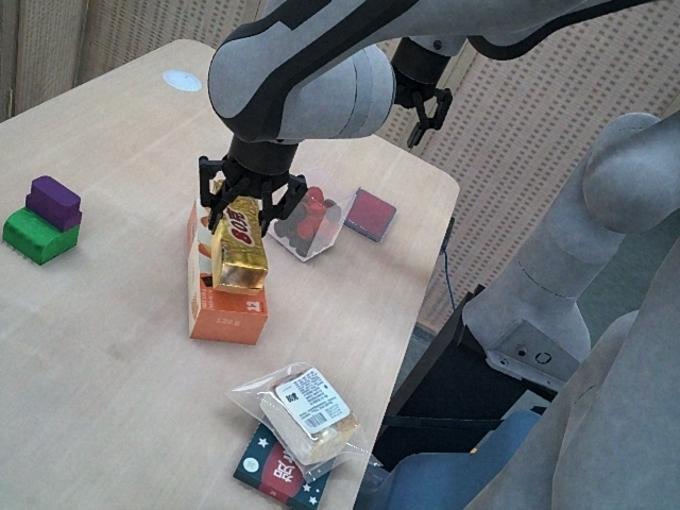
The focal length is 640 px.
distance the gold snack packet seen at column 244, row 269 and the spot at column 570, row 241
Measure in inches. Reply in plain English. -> 17.5in
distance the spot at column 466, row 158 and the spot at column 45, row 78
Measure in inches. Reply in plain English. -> 45.1in
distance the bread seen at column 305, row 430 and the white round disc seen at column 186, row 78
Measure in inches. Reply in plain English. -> 33.3in
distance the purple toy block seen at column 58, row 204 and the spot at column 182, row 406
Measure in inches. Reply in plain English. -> 11.3in
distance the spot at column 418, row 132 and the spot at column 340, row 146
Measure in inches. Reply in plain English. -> 14.1in
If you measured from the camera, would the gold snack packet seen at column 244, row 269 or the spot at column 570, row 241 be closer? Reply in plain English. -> The nearer one is the gold snack packet seen at column 244, row 269.
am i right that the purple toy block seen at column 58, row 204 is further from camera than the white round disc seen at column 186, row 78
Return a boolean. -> False
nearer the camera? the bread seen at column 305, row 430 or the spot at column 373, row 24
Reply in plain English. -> It looks like the spot at column 373, row 24 is nearer.
